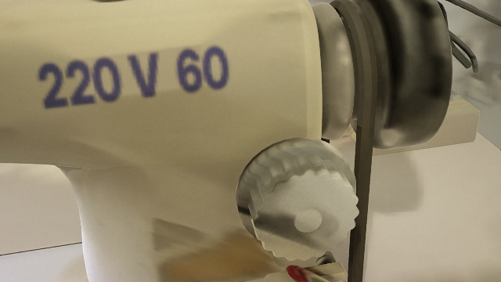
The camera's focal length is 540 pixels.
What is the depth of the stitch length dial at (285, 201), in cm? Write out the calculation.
Real size ≈ 6.1 cm
Edge pixels: (238, 214), (356, 184)
Size in the image = √((356 - 238)² + (214 - 184)²) = 122 px
Depth = focal length · real size / size in the image = 540 · 6.1 / 122 = 27.0 cm
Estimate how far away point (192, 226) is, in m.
0.28
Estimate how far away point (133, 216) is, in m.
0.28
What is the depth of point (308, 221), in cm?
25.7
